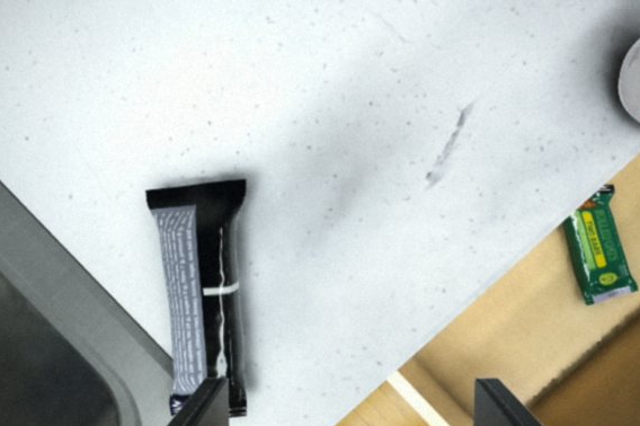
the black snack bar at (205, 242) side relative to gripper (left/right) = left
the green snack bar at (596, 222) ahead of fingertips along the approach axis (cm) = 20
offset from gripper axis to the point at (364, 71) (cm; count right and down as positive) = (+1, -14)
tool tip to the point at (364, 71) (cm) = 17
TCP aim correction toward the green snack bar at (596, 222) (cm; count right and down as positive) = (+25, -5)
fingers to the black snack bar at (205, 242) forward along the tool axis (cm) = 6
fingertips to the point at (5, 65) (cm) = 27
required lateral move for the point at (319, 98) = left
